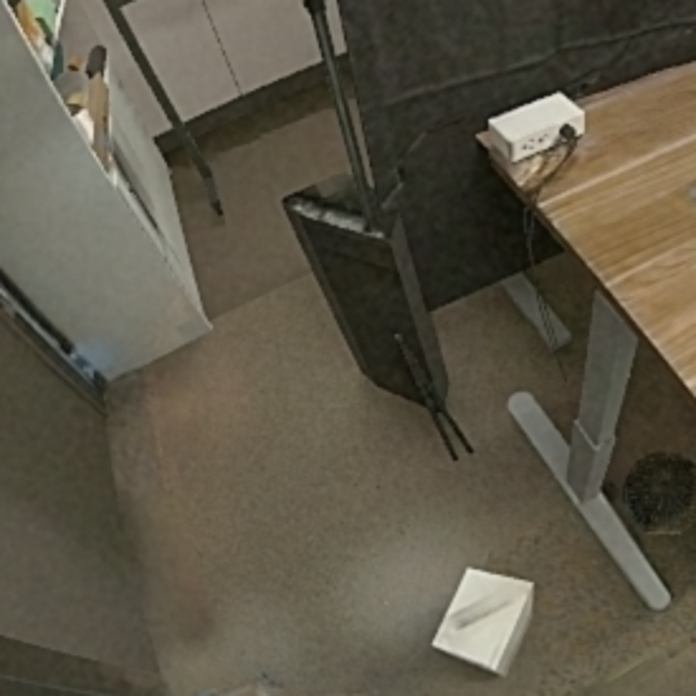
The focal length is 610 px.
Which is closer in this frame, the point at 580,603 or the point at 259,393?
the point at 580,603

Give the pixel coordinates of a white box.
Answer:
[530,135]

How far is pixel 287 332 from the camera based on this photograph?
6.398ft

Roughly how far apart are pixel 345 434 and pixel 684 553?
3.118 ft

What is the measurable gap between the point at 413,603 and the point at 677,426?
0.814 m

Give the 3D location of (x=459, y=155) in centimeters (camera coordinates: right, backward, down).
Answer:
(20.0, -105.8, -34.8)

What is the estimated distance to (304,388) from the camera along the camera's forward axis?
181.9cm

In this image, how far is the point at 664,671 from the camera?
1136 mm

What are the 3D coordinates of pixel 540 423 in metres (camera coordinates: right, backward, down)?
(0.493, -1.526, 0.204)

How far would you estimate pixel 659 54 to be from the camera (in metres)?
0.978

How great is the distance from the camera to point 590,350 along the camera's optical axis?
0.902 meters

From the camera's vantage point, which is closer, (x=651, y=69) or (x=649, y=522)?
(x=651, y=69)

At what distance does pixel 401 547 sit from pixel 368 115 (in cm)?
103.9

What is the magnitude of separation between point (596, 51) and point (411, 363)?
2.600 ft

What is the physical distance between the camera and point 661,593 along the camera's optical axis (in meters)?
1.207

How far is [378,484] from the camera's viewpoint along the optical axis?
1.596 metres

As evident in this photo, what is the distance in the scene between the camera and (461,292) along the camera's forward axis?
1.375m

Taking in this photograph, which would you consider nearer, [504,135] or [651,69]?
[504,135]
